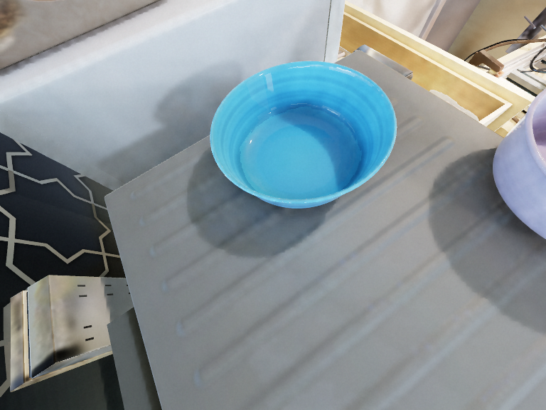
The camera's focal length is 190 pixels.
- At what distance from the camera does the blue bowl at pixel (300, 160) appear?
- 15.5 centimetres
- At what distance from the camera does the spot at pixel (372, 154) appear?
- 12.4 centimetres
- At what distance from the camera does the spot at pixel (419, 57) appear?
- 64.2 centimetres
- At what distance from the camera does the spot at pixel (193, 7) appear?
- 17.9 centimetres
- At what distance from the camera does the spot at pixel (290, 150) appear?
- 16.0 centimetres
